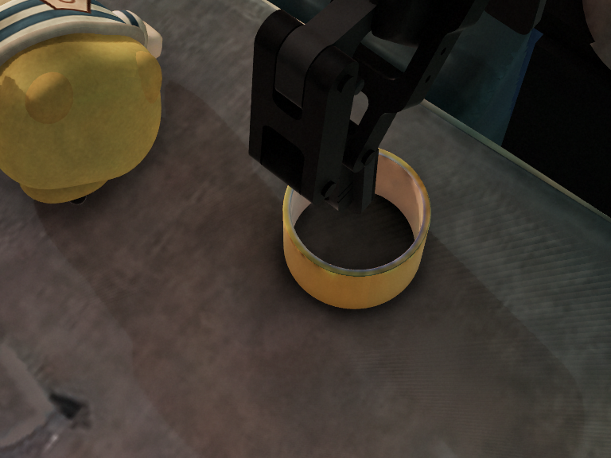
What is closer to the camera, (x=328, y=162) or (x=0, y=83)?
(x=328, y=162)

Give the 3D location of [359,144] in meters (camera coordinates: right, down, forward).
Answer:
(0.016, -0.024, 0.324)

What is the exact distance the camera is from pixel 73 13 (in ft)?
2.144

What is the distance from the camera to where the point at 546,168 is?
0.879 meters

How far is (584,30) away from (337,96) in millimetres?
509

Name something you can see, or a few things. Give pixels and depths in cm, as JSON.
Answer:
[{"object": "yellow tape roll", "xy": [361, 294], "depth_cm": 66.5}]

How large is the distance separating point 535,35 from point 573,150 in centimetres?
18.3

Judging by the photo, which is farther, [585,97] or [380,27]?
[585,97]

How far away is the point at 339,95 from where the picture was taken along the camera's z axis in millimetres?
282

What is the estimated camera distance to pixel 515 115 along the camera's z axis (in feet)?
2.803

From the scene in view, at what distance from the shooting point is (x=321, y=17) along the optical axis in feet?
0.929

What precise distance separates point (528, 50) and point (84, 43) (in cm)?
48.7

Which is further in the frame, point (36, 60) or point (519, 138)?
point (519, 138)

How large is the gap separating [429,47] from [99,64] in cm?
36.0

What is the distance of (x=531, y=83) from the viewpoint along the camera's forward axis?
810 mm

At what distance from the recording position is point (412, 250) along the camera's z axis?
0.648m

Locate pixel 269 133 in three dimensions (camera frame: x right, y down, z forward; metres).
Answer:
(-0.010, -0.027, 0.315)

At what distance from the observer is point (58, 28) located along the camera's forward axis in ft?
2.074
